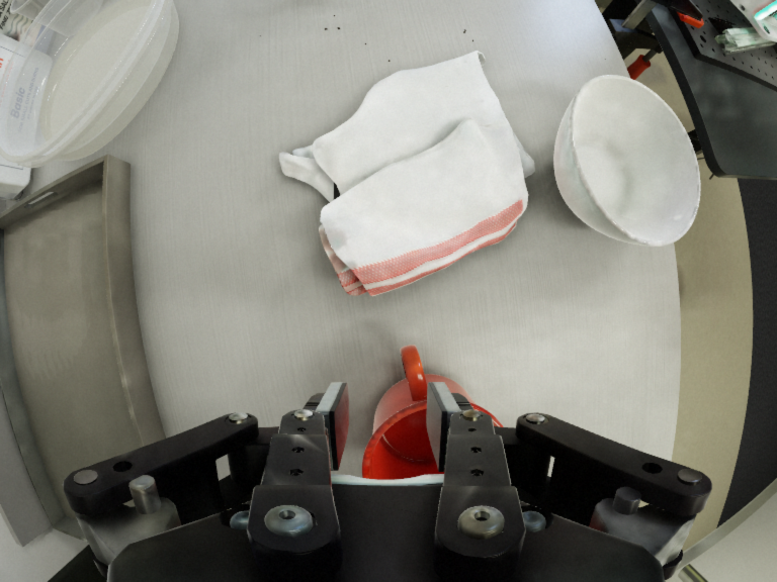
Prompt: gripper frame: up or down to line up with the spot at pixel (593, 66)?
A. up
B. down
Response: A

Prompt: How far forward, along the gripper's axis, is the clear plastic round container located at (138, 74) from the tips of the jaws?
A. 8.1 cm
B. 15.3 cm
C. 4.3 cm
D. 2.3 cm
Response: A

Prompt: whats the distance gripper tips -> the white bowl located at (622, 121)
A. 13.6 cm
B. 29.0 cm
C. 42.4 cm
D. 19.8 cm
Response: B

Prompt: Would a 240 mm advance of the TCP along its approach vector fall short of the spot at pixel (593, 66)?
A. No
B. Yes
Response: A

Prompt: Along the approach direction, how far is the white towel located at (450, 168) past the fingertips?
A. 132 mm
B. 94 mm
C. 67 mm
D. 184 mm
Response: B

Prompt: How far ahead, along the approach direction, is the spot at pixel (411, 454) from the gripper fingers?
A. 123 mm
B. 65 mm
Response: A

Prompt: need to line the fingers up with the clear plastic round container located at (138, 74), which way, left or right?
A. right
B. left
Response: B

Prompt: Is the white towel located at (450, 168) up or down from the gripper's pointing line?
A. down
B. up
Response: B

